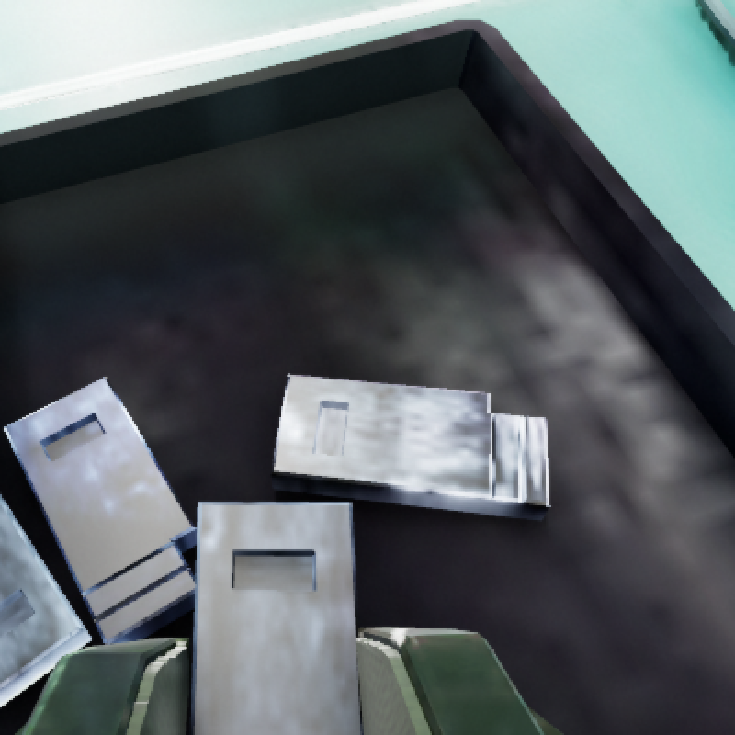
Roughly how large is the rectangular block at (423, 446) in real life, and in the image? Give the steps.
True span ≈ 4.1 cm
Edges: (279, 429), (547, 461)
Apparent span = sqrt((547 - 279)^2 + (461 - 429)^2) = 270 px
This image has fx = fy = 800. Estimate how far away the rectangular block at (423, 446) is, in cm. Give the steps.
Depth = focal length * true span / apparent span = 800 * 4.1 / 270 = 12.1 cm
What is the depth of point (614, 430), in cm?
13.0
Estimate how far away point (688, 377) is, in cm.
13.3
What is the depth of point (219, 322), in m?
0.149
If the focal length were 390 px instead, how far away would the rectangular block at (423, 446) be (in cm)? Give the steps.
Depth = focal length * true span / apparent span = 390 * 4.1 / 270 = 5.9 cm
